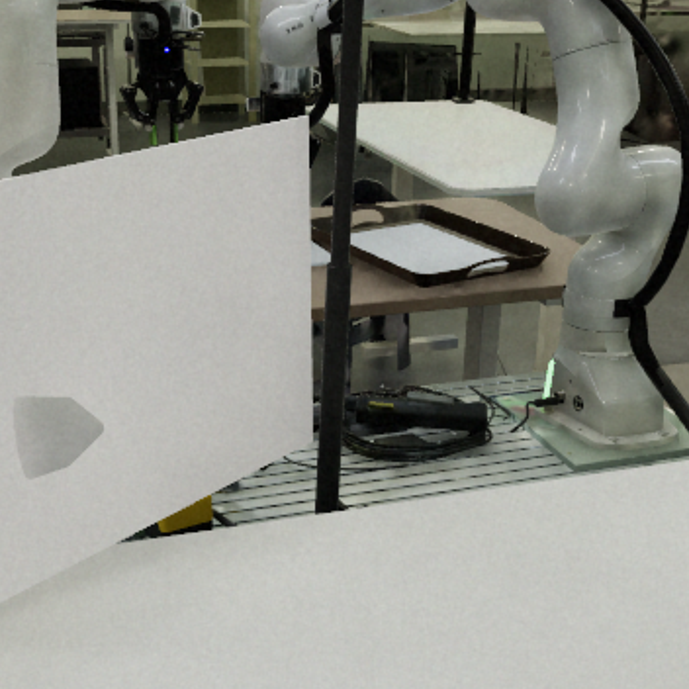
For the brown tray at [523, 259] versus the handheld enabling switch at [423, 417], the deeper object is the brown tray.
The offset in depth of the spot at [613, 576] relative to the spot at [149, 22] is -0.69 m.
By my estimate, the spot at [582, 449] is 1.72 m from the camera.
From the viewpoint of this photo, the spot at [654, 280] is 1.68 m away.
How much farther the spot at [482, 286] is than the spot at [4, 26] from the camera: 0.61 m.
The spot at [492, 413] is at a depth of 1.82 m.
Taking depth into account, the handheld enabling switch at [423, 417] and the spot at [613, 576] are 0.55 m apart.
